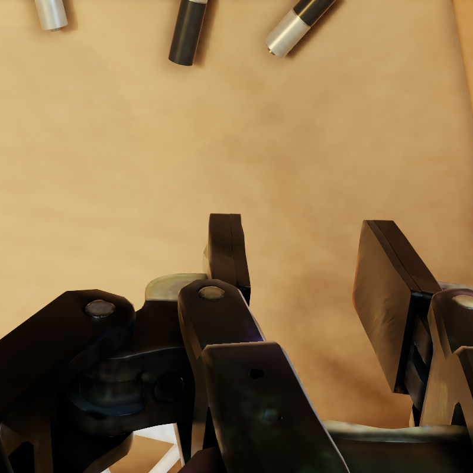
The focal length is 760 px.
Question: Self-check: in my camera frame, up or down to aim at the battery @ (301, 19)?
Answer: Up

Question: With depth held fixed, what translation aligns the gripper with the spot at pixel (61, 35)?
Answer: Left: 78 mm / up: 23 mm

Question: Along the line the hand is pointing, how far ahead of the fingertips does the battery @ (301, 19) lie?
Answer: 150 mm

Question: Tell me which way, left or right, the TCP should go for the battery @ (301, 19).
Answer: Right

Question: displacement to the spot at pixel (115, 65), fingertip origin, gripper axes
Answer: Left: 55 mm / up: 11 mm / forward: 170 mm

Question: Would the spot at pixel (61, 35) remain out ahead of the end effector after it moves 200 mm forward?
Answer: No

